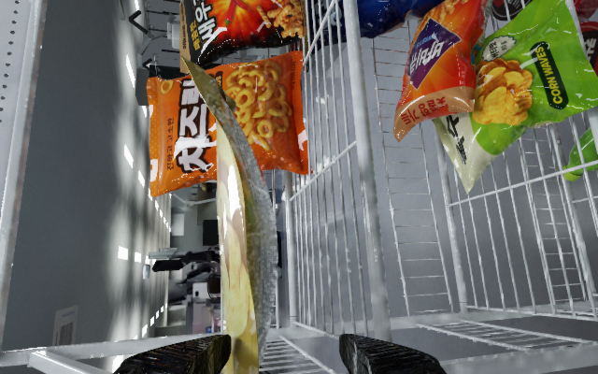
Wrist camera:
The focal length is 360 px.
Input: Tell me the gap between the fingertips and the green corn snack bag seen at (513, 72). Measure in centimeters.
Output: 41.0 centimeters
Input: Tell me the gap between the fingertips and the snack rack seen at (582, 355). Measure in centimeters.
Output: 27.5 centimeters
